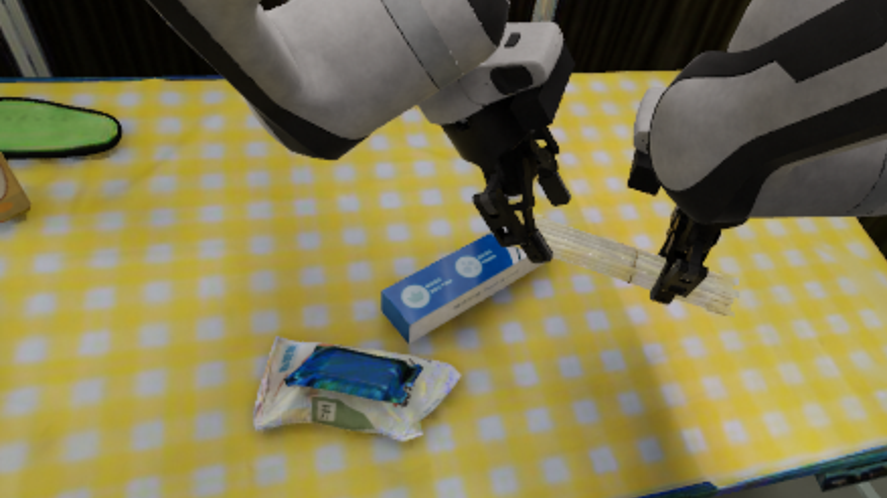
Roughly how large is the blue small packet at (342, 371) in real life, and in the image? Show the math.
Real span: about 10.5 cm
Opposite edges: (302, 364), (412, 383)
Span in pixels = sqrt((412 - 302)^2 + (383 - 364)^2) = 112 px
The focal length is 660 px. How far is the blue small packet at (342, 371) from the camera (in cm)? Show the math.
Distance = focal length * real span / span in pixels = 660 * 10.5 / 112 = 61.9 cm
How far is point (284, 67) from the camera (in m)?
0.358
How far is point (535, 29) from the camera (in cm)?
52.6
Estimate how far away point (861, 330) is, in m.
0.852
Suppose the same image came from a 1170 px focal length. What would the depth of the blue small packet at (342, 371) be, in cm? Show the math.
Distance = focal length * real span / span in pixels = 1170 * 10.5 / 112 = 109.7 cm
